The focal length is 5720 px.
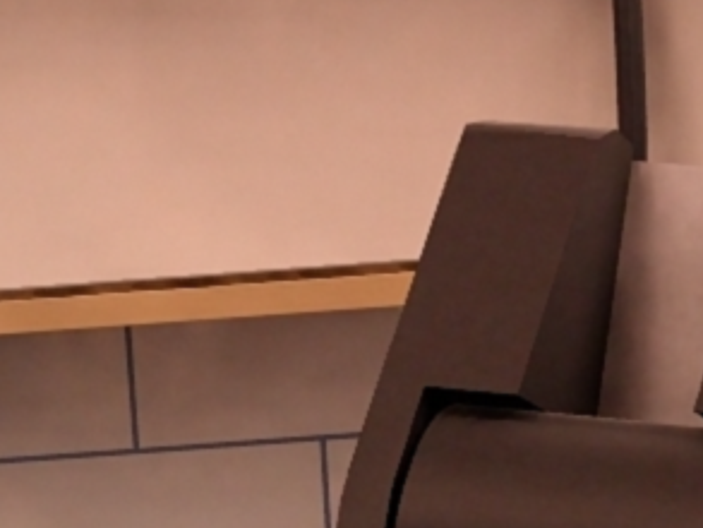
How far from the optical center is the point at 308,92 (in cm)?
141.6

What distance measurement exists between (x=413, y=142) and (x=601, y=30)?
5.4 centimetres

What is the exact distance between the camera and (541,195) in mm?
1121

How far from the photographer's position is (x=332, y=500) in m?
1.523

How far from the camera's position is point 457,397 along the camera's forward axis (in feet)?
3.633

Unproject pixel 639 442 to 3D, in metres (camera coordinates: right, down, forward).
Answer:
(0.054, 0.034, 1.083)

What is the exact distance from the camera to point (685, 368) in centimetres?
113.7

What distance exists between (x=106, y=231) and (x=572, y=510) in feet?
1.214

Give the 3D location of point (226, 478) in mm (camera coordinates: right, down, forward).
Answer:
(-33, 57, 1519)

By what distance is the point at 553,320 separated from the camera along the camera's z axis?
110.9cm

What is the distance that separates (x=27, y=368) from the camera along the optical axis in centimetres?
150.4

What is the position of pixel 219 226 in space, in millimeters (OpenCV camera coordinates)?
(-33, -9, 1427)

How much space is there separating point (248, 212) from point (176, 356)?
90mm

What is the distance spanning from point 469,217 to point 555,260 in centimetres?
2.2

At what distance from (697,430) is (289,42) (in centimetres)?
34.4

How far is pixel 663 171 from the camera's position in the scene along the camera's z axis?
45.13 inches

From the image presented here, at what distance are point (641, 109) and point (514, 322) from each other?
30.8 centimetres

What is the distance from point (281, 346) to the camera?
1.507 meters
